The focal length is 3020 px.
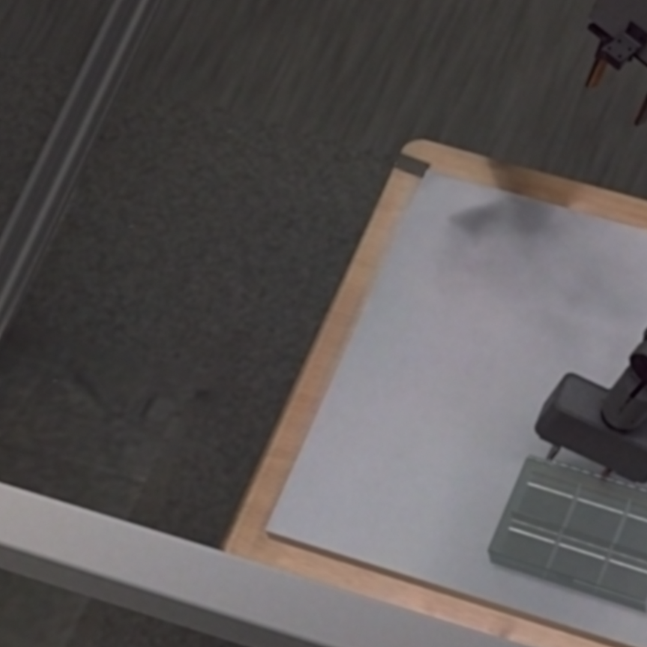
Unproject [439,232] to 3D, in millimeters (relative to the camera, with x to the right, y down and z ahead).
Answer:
(135, -106, 3518)

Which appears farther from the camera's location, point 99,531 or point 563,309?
point 563,309

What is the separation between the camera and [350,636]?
1.76 m

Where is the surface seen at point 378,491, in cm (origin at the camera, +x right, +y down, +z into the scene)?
(6.2, 18.7, 336.1)

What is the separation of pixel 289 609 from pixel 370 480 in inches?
62.96

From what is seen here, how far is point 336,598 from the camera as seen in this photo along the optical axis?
5.810 feet

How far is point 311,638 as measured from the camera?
1.76m

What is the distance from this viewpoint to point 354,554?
3.33 metres

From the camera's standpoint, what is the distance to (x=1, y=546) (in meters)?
1.82

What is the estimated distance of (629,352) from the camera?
3410 millimetres

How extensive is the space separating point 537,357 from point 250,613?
1.68m

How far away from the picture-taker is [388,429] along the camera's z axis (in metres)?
3.40

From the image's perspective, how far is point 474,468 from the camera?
3.36 m

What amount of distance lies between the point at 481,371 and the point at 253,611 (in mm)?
1666

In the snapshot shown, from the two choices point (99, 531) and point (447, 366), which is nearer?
point (99, 531)

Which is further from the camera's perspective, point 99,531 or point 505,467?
point 505,467

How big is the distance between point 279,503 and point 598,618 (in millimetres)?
382

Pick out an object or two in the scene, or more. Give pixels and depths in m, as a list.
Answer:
- clear divided box (603, 543): 3.242 m
